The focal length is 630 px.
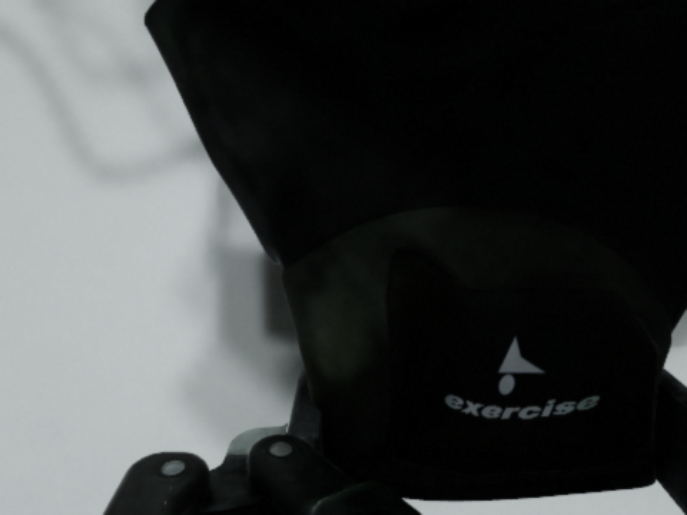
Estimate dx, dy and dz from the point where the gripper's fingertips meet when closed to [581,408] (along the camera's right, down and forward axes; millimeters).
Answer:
(17, -3, -35)

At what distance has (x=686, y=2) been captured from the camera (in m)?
0.14

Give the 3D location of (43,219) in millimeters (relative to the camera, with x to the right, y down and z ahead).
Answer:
(-97, -12, 201)

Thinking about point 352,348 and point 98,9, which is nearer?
point 352,348

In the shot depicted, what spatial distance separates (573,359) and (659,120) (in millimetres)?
56

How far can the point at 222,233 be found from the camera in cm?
20.2

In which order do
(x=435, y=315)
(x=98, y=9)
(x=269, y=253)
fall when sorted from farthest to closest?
(x=98, y=9) > (x=269, y=253) > (x=435, y=315)

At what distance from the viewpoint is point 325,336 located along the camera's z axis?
13.0 cm

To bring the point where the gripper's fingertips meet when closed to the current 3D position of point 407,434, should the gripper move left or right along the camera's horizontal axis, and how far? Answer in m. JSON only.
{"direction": "left", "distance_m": 0.022}

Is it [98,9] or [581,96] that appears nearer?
[581,96]

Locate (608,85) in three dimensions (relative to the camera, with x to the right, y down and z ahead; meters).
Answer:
(0.058, -0.037, 0.137)

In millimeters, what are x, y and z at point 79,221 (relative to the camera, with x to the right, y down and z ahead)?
(-86, -12, 201)

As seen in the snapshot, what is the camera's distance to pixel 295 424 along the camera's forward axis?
0.13 metres

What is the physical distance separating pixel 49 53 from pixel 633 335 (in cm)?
18.0

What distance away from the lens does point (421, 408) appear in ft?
0.42

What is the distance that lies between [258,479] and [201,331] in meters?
0.11

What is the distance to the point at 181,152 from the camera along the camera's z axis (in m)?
0.20

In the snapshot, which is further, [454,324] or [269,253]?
[269,253]

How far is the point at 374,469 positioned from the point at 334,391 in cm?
1.9

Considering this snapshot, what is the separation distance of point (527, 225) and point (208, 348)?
0.390ft

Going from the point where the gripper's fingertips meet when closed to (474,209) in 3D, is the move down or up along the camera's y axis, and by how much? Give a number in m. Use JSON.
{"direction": "up", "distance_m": 0.046}

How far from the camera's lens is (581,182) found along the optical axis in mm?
139

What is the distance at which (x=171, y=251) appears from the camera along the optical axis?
0.20 metres

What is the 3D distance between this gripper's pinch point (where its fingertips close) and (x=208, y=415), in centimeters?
9.6

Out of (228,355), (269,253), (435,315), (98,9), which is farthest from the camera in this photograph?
(228,355)

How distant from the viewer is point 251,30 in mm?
125

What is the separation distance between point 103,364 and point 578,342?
6.08 inches
